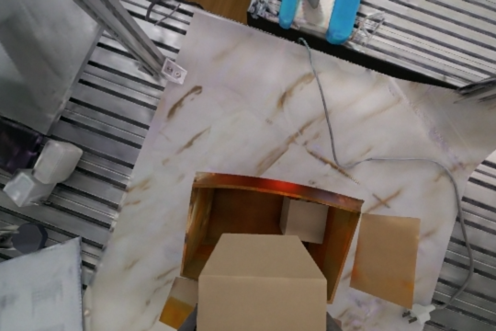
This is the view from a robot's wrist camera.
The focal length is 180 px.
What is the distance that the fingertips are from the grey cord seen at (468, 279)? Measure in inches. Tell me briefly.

Estimated at 17.6 inches.

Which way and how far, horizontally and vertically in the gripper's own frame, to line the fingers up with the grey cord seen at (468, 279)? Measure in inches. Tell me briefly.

Go 14.9 inches to the right and 4.0 inches down.

